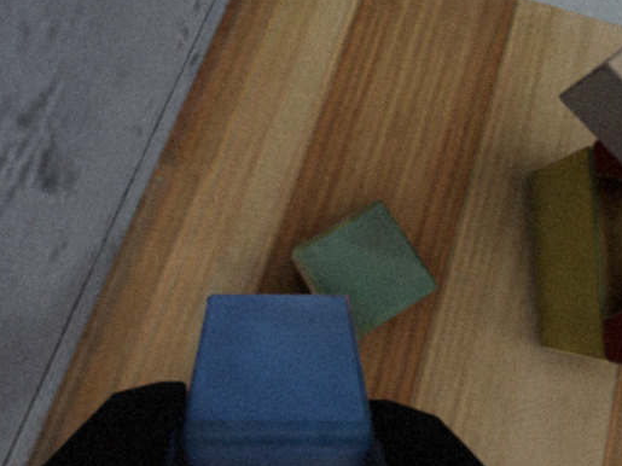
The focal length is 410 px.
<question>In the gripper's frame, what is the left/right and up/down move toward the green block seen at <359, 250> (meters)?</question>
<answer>right: 0.022 m; up: 0.019 m</answer>
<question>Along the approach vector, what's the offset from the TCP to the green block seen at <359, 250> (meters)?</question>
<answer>0.046 m</answer>
